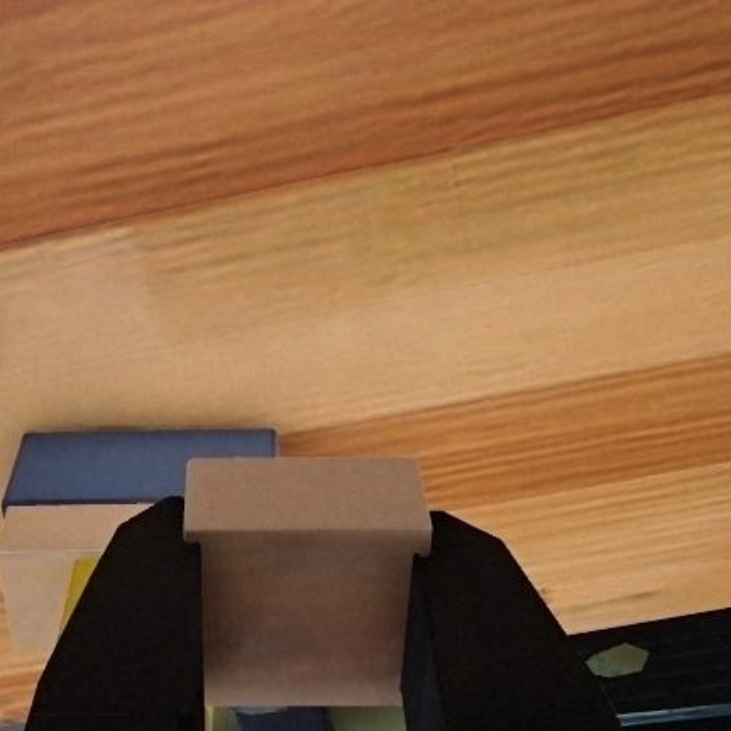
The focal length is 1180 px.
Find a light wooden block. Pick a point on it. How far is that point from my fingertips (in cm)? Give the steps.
Where the fingertips would meet: pixel (301, 572), depth ~ 15.2 cm
Light wooden block: pixel (322, 559), depth ~ 14.0 cm
Forward = object depth - fingertip depth = 14.0 - 15.2 = -1.2 cm
Right of the fingertips ~ 0.2 cm
Down from the fingertips ~ -0.4 cm
Total distance = sqrt(forward**2 + right**2 + down**2) = sqrt((-1.2)**2 + 0.2**2 + (-0.4)**2) = 1.3 cm
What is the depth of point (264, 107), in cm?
23.7
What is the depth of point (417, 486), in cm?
14.4
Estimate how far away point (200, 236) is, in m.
0.25
